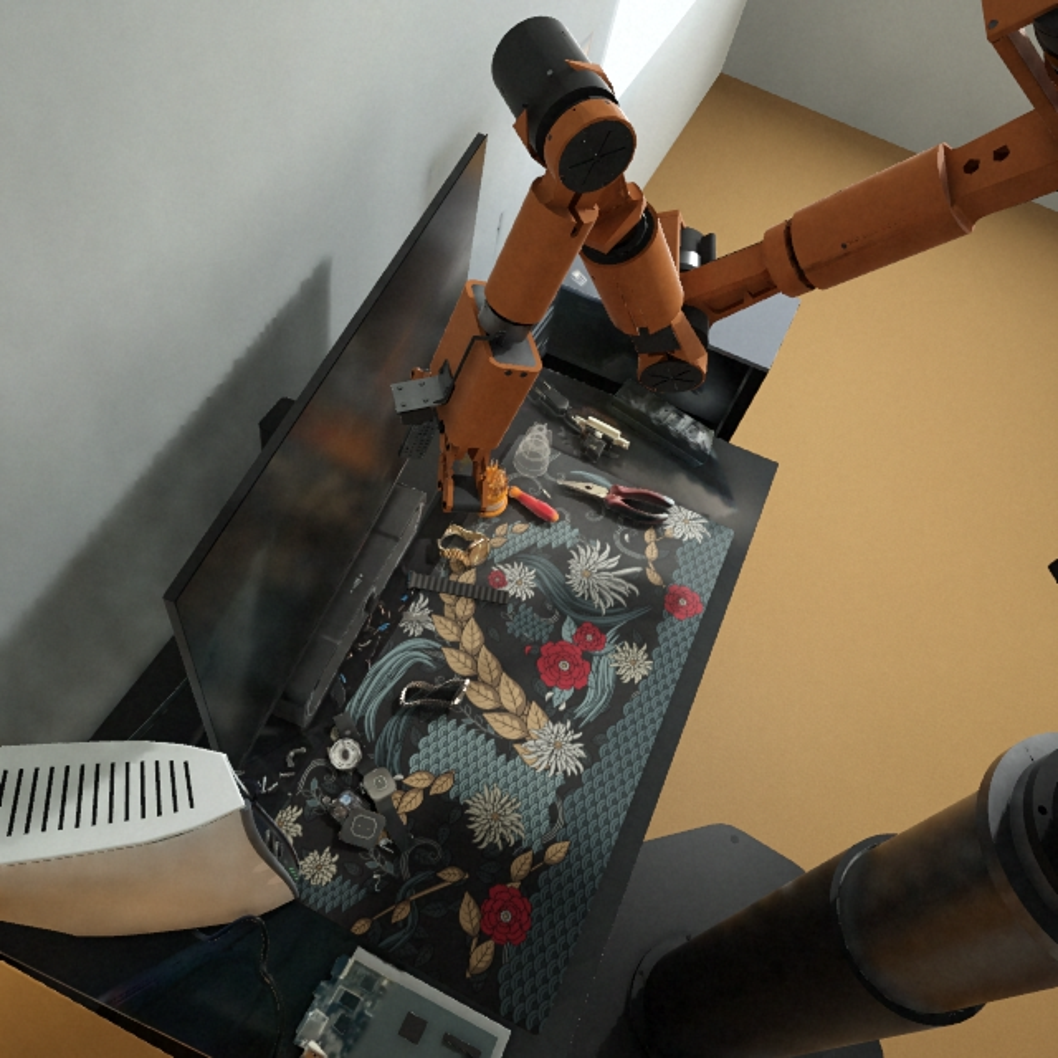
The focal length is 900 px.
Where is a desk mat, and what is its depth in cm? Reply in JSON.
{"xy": [529, 799], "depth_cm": 103.6}
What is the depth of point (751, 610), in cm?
214.9
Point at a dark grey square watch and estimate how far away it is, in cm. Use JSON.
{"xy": [356, 825], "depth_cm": 97.3}
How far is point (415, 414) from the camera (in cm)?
64.3
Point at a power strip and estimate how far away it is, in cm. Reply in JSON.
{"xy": [653, 410], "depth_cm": 139.0}
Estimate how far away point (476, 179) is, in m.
0.995
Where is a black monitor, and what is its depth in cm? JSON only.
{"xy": [306, 483], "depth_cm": 79.1}
